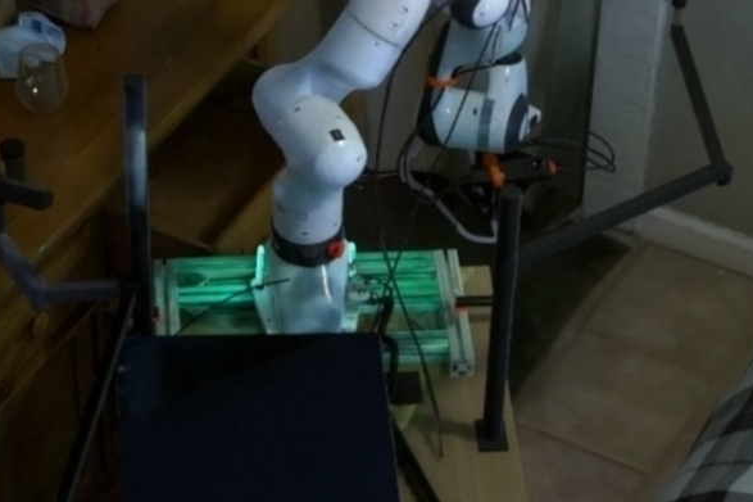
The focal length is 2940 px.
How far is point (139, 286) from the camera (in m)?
4.525
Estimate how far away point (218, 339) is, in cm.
454.4
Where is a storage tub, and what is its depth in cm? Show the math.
Position in the image: (302, 411)
Endpoints: (120, 465), (395, 459)
Apparent span = sqrt((395 - 120)^2 + (465 - 459)^2) = 275 px
Actual span: about 40.6 cm
Depth = focal length * actual span / apparent span = 2940 * 40.6 / 275 = 434.1 cm
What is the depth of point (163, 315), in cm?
480.1
